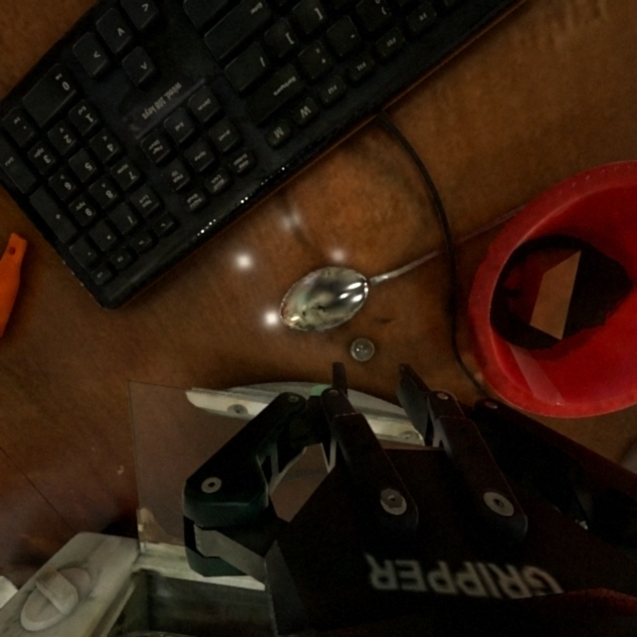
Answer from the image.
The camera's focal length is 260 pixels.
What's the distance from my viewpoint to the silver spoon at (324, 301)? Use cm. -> 19.3 cm or so.
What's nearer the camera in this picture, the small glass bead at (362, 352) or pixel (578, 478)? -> Pixel (578, 478) is closest.
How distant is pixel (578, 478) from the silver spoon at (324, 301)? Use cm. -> Just about 15.0 cm.
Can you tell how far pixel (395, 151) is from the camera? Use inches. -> I'd say 6.8 in.
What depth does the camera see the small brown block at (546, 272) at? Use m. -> It's about 0.166 m away.
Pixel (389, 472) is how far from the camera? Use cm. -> I'd say 7.1 cm.
